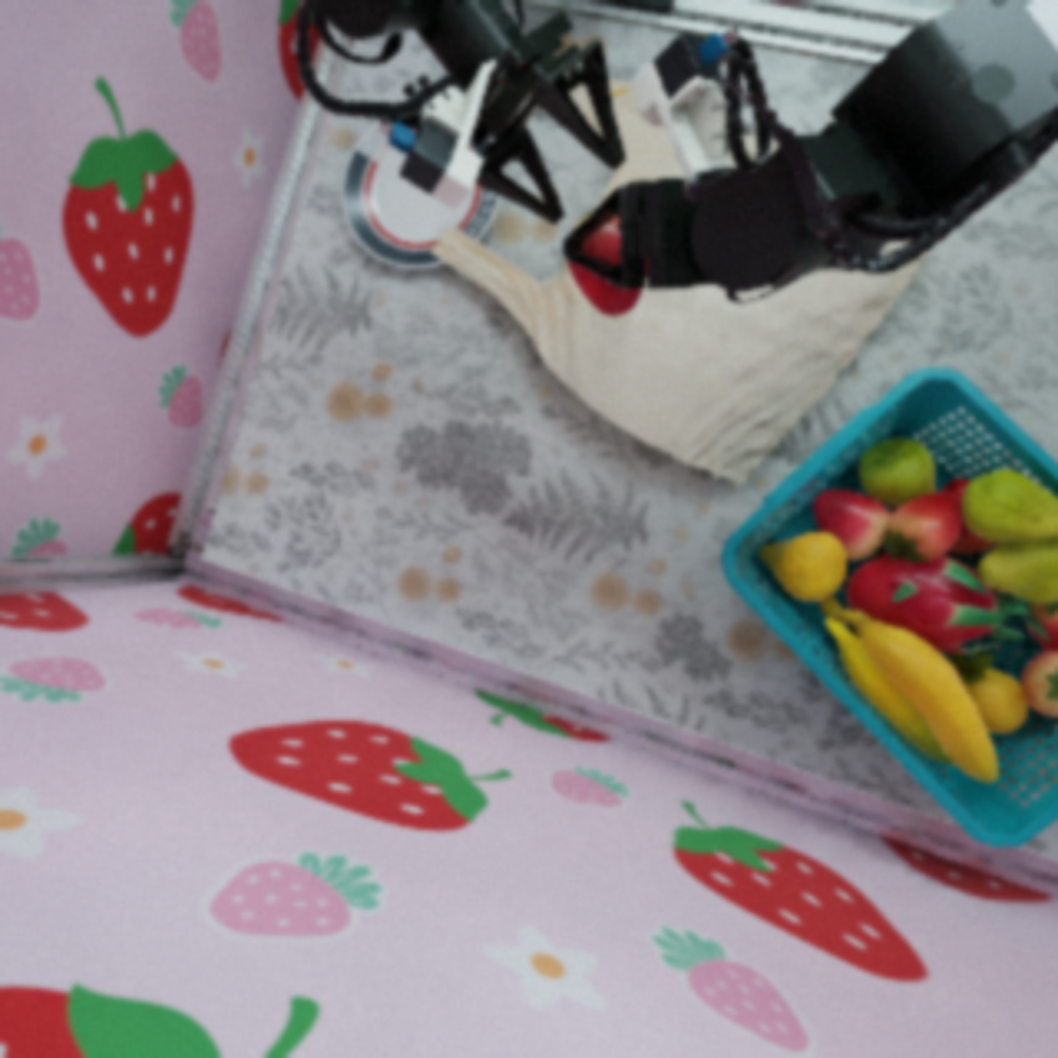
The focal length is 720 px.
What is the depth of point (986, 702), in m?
0.66
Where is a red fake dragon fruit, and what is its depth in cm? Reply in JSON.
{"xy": [927, 590], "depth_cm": 63.4}
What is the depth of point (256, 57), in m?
0.78
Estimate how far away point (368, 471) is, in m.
0.81
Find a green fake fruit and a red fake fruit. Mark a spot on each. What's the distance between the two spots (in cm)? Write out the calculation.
Green fake fruit: pixel (1019, 504), depth ≈ 59.4 cm
Red fake fruit: pixel (838, 520), depth ≈ 68.5 cm
Difference in the image plane ≈ 11.0 cm
Depth difference = 68.5 - 59.4 = 9.1 cm
Total distance = √(difference in the image plane² + depth difference²) = √(11.0² + 9.1²) = 14.3 cm
